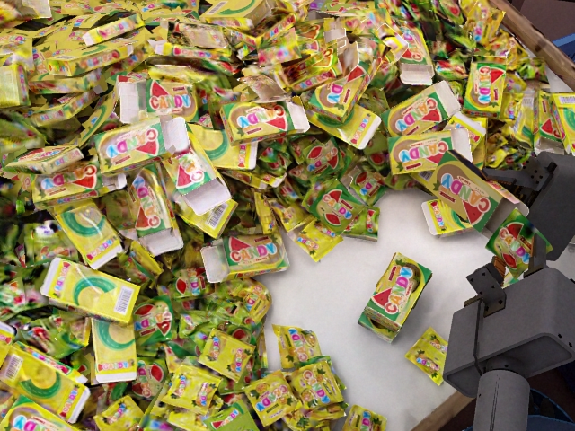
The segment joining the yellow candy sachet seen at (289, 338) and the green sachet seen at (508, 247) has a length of 36.5 cm.
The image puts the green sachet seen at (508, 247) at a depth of 87.8 cm.
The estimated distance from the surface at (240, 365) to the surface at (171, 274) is 16.8 cm.
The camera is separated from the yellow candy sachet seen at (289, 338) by 111.0 cm.
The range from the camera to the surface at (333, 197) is 116.7 cm.
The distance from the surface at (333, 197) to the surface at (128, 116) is 32.4 cm.
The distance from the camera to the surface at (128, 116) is 104.0 cm.
